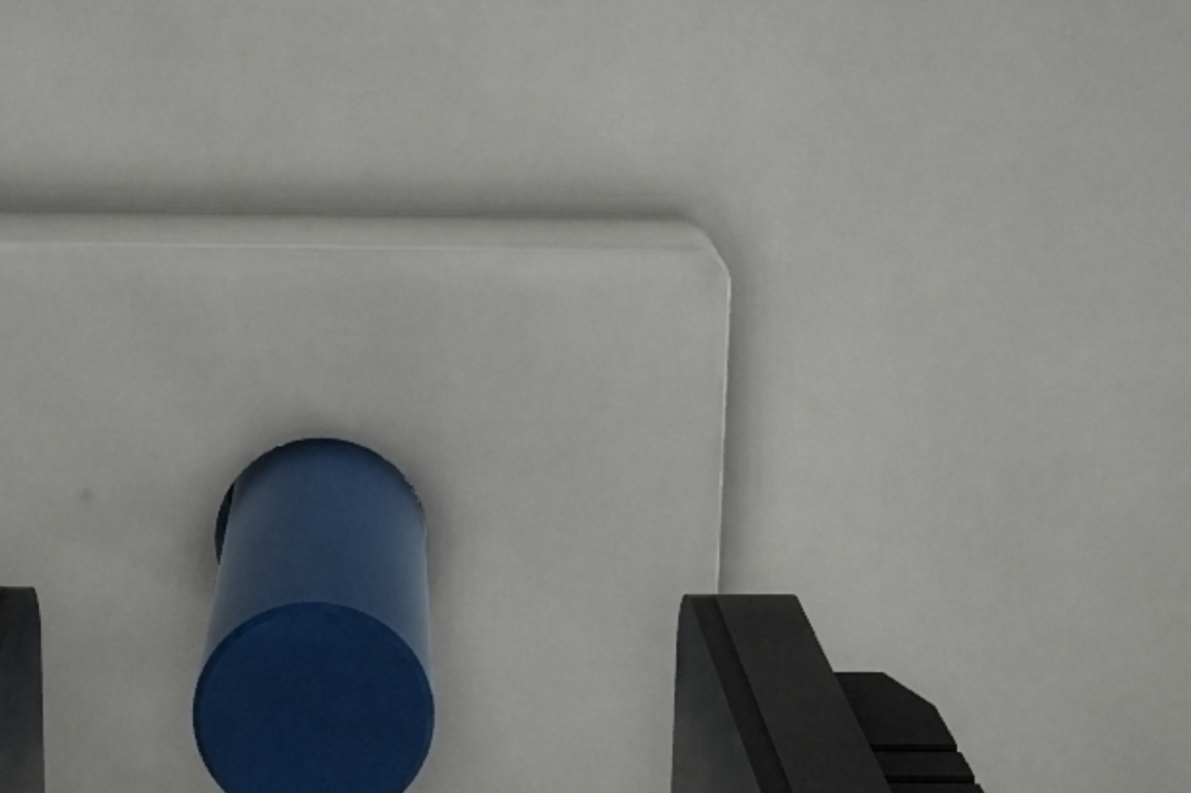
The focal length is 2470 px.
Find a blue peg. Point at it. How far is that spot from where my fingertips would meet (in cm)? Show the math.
Where the fingertips would meet: pixel (356, 769), depth ≈ 15.1 cm
Blue peg: pixel (305, 583), depth ≈ 16.5 cm
Forward = object depth - fingertip depth = 16.5 - 15.1 = 1.4 cm
Right of the fingertips ≈ -0.4 cm
Down from the fingertips ≈ -0.9 cm
Straight-line distance = √(forward² + right² + down²) = √(1.4² + (-0.4)² + (-0.9)²) = 1.7 cm
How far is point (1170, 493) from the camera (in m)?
0.211
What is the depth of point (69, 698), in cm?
20.0
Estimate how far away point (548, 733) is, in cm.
20.1
